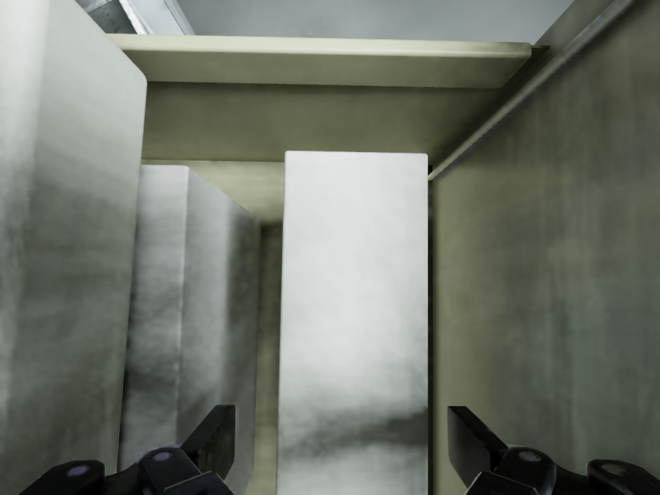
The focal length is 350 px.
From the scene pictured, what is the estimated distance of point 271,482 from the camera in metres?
0.304

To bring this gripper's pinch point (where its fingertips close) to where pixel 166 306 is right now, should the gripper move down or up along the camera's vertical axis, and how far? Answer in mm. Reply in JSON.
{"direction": "up", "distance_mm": 49}

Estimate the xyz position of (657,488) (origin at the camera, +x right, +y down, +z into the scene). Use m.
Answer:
(0.075, 0.056, 0.080)

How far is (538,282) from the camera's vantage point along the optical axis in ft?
0.517

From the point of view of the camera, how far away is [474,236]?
227 mm

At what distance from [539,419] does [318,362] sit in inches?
4.06

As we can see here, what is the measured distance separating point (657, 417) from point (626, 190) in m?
0.068

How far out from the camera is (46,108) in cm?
9.7

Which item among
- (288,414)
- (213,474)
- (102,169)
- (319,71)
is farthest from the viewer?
(319,71)

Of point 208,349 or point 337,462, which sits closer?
point 337,462

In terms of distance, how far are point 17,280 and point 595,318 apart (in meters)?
0.180

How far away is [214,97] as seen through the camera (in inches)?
7.96

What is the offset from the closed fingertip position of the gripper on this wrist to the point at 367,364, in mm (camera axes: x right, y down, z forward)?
(11, -26, -7)

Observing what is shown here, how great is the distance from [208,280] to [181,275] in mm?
32

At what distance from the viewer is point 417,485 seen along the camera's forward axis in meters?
0.140

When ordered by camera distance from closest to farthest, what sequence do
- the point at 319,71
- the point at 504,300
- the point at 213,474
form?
the point at 213,474
the point at 319,71
the point at 504,300

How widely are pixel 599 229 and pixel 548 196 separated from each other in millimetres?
33

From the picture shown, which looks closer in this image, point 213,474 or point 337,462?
point 213,474

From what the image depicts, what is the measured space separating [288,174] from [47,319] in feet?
0.313

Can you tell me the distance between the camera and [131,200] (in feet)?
0.459

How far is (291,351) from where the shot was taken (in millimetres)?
144

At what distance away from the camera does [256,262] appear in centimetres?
29.9

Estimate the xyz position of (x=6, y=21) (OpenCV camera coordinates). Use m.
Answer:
(-0.084, -0.059, 0.090)

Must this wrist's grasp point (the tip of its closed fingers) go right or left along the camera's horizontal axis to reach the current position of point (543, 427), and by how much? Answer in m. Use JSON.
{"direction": "right", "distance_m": 0.089}

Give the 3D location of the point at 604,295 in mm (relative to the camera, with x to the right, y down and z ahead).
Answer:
(95, 17, 120)

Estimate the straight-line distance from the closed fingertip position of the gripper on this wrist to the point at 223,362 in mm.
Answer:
89

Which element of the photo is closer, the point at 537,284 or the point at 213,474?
the point at 213,474
